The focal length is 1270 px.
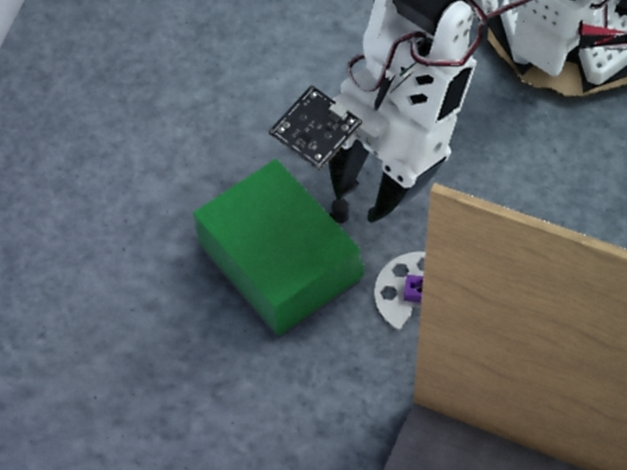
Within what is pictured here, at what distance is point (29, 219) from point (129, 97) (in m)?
0.124

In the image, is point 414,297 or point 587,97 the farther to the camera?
point 587,97

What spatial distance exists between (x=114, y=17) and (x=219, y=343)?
0.987ft

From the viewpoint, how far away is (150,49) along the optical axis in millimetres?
979

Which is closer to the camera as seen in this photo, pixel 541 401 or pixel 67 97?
pixel 541 401

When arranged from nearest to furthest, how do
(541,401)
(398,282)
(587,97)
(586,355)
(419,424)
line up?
(586,355) → (541,401) → (419,424) → (398,282) → (587,97)

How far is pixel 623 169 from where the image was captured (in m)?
0.906

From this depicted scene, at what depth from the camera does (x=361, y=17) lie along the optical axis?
3.239 ft

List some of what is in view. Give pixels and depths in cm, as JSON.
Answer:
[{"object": "green box", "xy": [291, 268], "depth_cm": 82.1}, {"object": "white disc", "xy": [396, 315], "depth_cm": 84.9}]

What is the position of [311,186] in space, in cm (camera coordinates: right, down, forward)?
(-0.1, -3.5, 90.9)

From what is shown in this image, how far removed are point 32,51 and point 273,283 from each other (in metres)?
0.307

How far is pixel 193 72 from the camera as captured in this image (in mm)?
965

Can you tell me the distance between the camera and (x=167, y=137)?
93.5 cm

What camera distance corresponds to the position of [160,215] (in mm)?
901

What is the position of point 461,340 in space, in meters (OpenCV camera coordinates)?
(0.083, 0.059, 0.711)

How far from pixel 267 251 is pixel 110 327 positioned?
12.2cm

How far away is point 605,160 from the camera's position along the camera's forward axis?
91.1 centimetres

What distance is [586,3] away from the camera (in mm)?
844
